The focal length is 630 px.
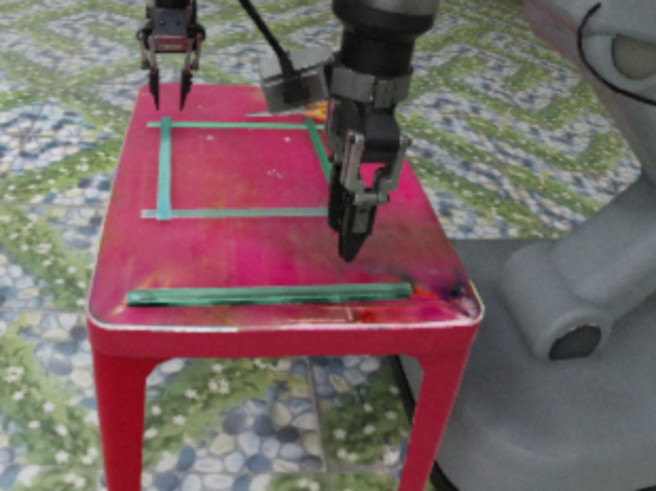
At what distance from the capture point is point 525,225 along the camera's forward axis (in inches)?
73.78

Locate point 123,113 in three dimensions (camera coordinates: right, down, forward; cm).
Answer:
(-69.9, -45.1, 206.1)

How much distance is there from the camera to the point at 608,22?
64.5cm

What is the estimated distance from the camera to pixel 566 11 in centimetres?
67.3

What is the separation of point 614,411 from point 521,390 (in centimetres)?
16.4

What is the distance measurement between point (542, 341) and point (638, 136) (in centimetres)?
35.8

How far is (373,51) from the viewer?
38.8cm

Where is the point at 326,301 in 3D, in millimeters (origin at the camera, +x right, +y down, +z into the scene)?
(-1, 61, 685)

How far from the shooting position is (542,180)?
7.034ft

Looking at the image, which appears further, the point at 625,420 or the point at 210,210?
the point at 625,420

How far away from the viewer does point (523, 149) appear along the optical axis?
2338 millimetres

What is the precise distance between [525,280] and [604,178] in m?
1.443

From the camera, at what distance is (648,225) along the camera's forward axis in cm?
94.9

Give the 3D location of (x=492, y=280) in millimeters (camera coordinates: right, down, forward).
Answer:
(307, 66, 1162)

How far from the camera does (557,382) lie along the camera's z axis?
3.164 feet

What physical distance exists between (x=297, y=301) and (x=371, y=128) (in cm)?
31.3

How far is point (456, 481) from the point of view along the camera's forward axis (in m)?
0.975

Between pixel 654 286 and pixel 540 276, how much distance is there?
20.2 centimetres

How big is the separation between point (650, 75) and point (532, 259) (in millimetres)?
435
